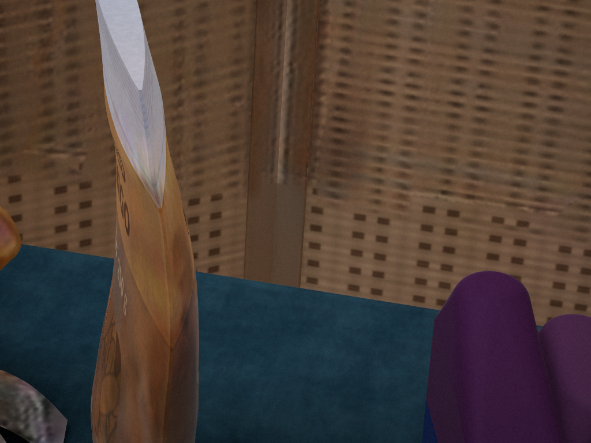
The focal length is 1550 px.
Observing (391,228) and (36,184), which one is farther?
(391,228)

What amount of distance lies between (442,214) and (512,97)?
0.132 meters

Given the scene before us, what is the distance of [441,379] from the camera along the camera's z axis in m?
0.566

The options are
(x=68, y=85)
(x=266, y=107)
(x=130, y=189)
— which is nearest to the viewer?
(x=130, y=189)

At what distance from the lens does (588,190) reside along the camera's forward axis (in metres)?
1.338

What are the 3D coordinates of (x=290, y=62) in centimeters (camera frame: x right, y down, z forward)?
(-0.4, -13.8, 134.7)

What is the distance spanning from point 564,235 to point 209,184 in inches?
12.47

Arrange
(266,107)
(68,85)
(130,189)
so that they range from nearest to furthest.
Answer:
1. (130,189)
2. (68,85)
3. (266,107)

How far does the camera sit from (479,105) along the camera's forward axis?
4.346ft

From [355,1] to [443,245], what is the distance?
24.1 centimetres

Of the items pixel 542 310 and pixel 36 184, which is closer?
pixel 36 184

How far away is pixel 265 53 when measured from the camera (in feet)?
4.382

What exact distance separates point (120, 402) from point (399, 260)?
0.951 m

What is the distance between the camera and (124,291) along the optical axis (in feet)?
1.564

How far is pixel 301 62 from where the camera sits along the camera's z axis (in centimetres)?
134.5

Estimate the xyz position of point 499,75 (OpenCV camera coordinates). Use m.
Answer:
(0.172, -0.123, 1.307)

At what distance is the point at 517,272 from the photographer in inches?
54.88

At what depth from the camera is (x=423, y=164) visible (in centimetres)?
136.5

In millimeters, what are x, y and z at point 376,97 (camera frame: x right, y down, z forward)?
(70, -108, 1346)

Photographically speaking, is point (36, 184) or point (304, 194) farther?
point (304, 194)

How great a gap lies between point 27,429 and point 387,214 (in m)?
0.801

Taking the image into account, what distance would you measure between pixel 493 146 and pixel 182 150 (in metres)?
0.270

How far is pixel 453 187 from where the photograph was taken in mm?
1368
